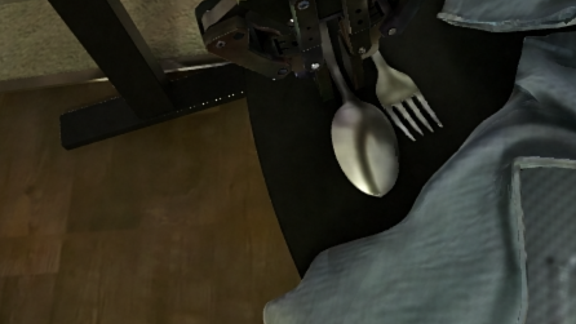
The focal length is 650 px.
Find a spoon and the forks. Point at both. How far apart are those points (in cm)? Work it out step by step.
Spoon: at (353, 145), depth ≈ 37.2 cm
Forks: at (390, 92), depth ≈ 40.1 cm
Offset across the image ≈ 4.3 cm
Depth offset = 40.1 - 37.2 = 2.9 cm
Total distance = √(offset across the image² + depth offset²) = √(4.3² + 2.9²) = 5.2 cm
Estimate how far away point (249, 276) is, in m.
1.136
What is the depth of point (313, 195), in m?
0.382
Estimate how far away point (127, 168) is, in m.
1.286
